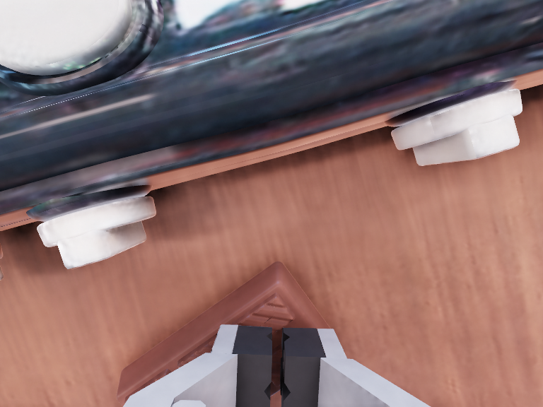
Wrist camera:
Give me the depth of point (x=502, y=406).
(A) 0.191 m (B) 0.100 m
(B)

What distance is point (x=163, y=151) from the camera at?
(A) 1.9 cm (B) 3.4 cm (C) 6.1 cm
(C)

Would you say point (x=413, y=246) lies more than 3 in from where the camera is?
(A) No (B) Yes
(B)

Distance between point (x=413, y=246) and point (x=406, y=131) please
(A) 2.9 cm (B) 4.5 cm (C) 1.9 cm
(B)

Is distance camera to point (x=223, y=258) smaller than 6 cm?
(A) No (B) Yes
(A)

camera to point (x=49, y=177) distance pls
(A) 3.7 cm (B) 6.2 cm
(B)

